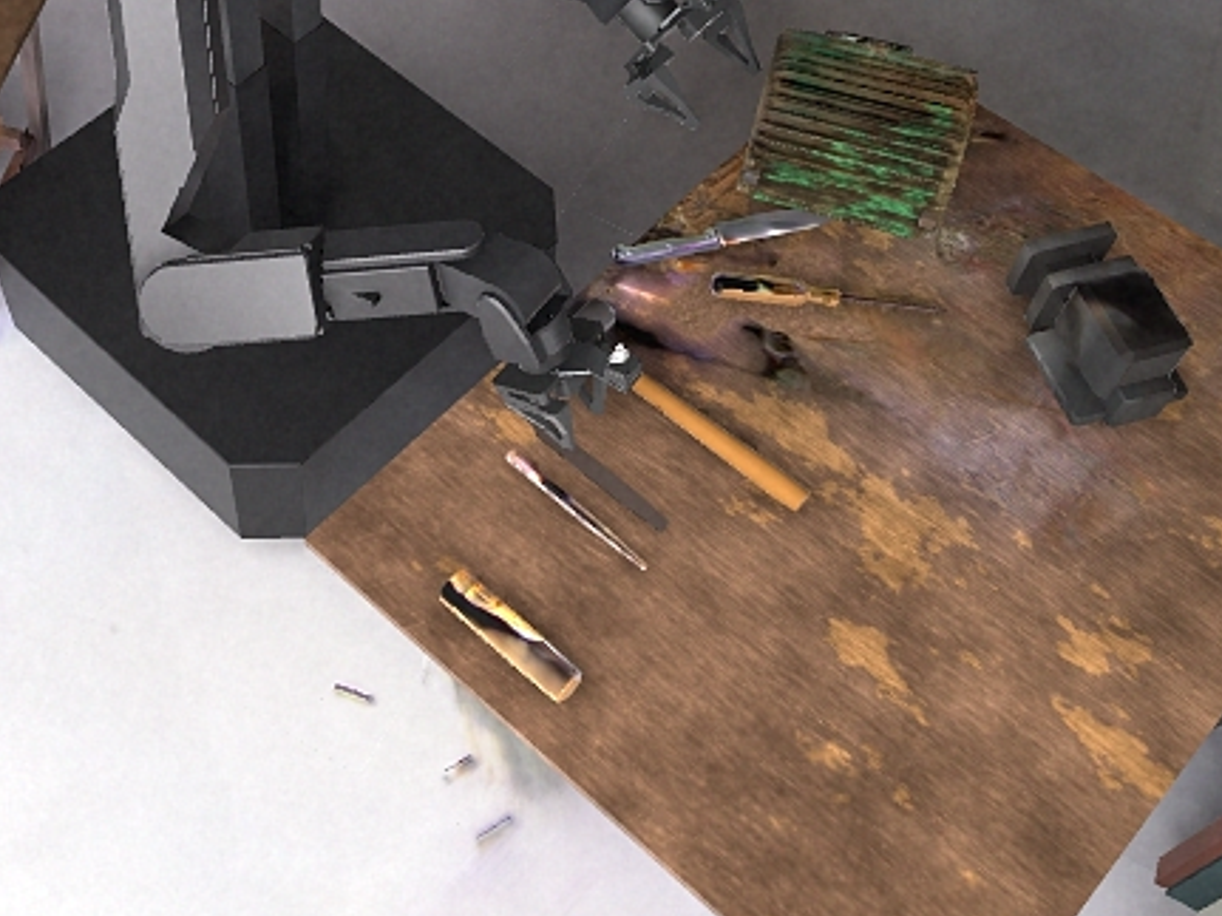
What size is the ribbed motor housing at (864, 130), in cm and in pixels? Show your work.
Real size ~ 20.8 cm
Endpoints: (760, 103), (963, 156)
Size in pixels = sqrt((963 - 760)**2 + (156 - 103)**2) = 210 px
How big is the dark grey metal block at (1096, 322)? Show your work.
Real size ~ 20.7 cm
Endpoints: (1046, 235), (1151, 416)
Size in pixels = sqrt((1151 - 1046)**2 + (416 - 235)**2) = 209 px
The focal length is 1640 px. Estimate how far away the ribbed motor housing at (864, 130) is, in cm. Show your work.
Distance from the camera = focal length * real size / size in pixels = 1640 * 20.8 / 210 = 162.4 cm
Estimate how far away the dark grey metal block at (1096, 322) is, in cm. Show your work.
Distance from the camera = focal length * real size / size in pixels = 1640 * 20.7 / 209 = 162.4 cm
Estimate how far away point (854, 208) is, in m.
1.708
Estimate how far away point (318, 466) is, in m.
2.076
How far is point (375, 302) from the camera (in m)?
1.500
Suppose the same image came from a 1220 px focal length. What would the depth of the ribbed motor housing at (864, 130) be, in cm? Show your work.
Distance from the camera = focal length * real size / size in pixels = 1220 * 20.8 / 210 = 120.8 cm
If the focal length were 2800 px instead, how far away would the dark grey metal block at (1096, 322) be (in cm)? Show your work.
Distance from the camera = focal length * real size / size in pixels = 2800 * 20.7 / 209 = 277.3 cm
